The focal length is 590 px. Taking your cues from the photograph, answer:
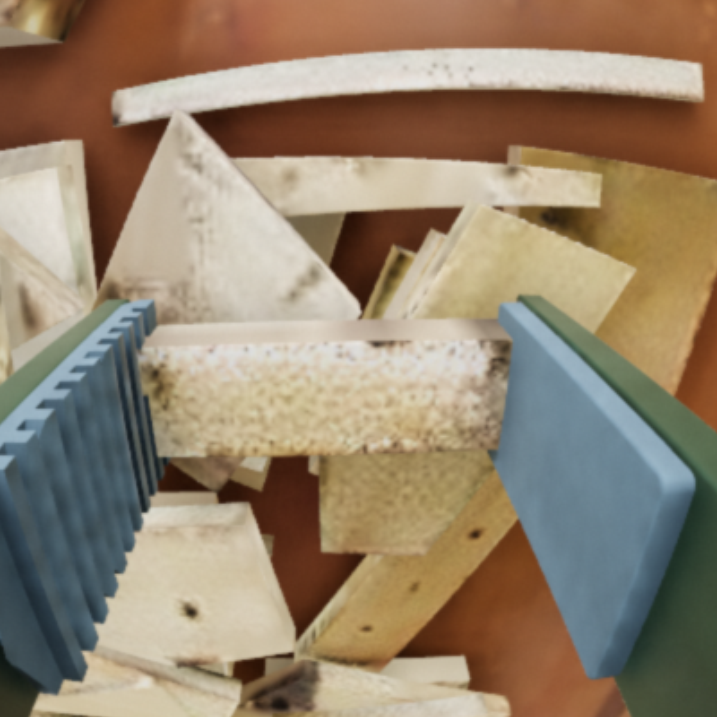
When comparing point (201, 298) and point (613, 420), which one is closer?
point (613, 420)

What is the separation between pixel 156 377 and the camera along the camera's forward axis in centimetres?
7.3

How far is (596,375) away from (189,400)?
1.95 inches

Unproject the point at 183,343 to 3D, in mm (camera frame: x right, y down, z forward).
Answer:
(-22, -2, 72)

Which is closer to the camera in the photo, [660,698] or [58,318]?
[660,698]

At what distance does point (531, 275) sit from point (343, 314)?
0.092 feet

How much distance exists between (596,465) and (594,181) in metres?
0.057

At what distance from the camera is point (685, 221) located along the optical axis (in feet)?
0.324

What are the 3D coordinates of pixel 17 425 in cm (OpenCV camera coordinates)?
(-2.8, 0.5, 4.3)

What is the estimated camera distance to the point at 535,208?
3.82 inches

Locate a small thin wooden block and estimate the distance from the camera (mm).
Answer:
[294,393], 75 mm

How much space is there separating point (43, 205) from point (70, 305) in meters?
0.017

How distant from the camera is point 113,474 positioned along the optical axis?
60mm

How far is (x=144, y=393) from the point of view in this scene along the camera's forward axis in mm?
74

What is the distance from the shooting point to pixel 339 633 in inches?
5.13

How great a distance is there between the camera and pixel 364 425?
0.077 metres

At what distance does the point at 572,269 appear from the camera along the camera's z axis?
0.275 feet

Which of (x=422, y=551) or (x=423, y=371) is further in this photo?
(x=422, y=551)
